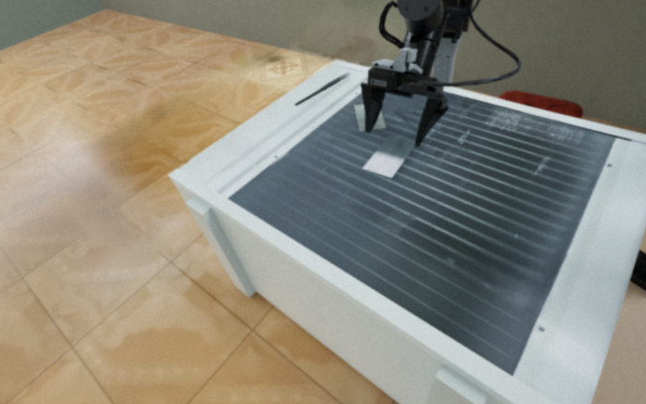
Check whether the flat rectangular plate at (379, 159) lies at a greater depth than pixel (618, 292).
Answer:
Yes.
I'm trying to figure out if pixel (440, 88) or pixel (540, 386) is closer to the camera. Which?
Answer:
pixel (540, 386)
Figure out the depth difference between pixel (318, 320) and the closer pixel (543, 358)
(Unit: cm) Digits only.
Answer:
24.8
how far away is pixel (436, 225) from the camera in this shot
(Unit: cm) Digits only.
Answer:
48.8
